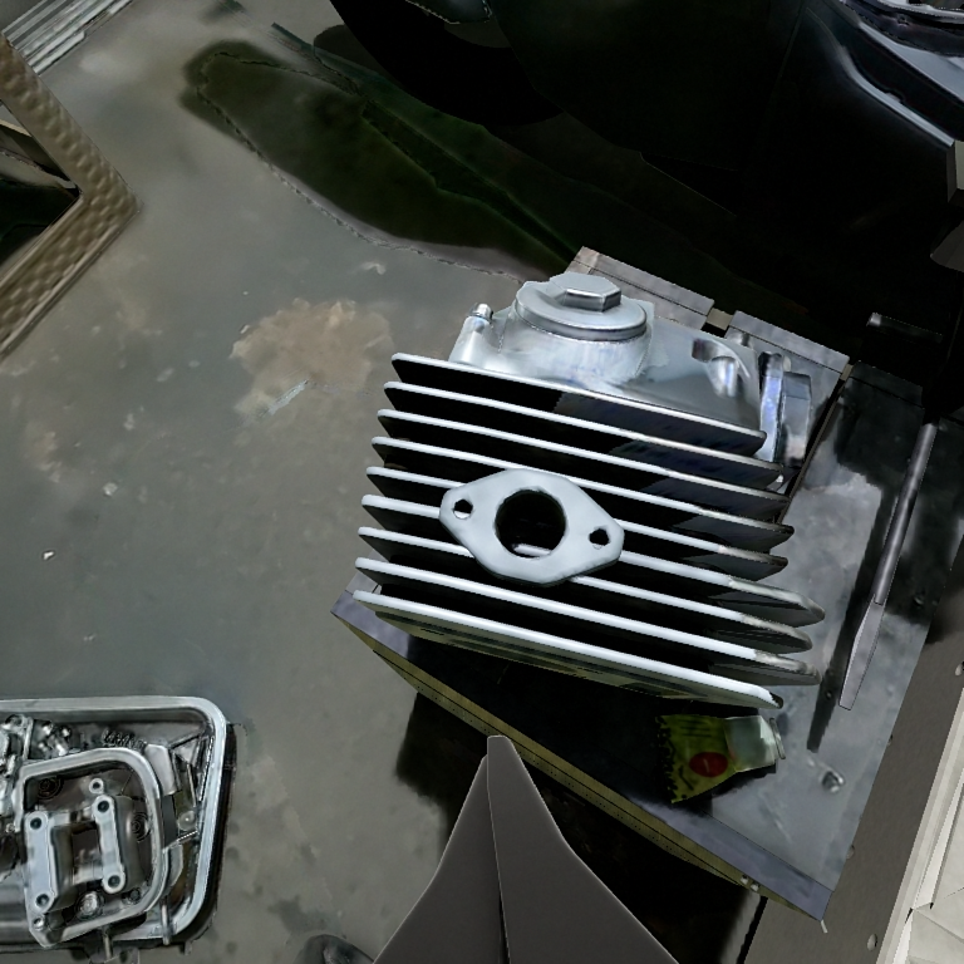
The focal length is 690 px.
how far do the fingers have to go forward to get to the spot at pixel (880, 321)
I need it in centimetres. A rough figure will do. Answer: The spot at pixel (880, 321): 27 centimetres.
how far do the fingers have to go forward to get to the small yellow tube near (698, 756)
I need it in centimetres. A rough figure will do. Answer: The small yellow tube near (698, 756): 16 centimetres.
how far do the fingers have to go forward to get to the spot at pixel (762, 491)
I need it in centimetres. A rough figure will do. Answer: The spot at pixel (762, 491): 13 centimetres.
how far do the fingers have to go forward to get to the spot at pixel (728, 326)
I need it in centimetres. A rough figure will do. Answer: The spot at pixel (728, 326): 35 centimetres.
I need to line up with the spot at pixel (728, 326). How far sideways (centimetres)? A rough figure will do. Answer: It comes to 16 centimetres right.
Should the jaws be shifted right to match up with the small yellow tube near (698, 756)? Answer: Yes.
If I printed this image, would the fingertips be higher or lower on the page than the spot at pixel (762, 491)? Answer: The fingertips are lower in the image.
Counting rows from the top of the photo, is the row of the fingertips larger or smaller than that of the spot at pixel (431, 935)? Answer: The row number is smaller for the fingertips.
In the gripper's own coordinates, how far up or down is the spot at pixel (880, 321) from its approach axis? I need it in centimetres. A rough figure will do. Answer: Shift 3 centimetres up.
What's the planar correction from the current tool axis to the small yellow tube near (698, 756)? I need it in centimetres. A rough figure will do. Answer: Shift 10 centimetres right and 15 centimetres down.
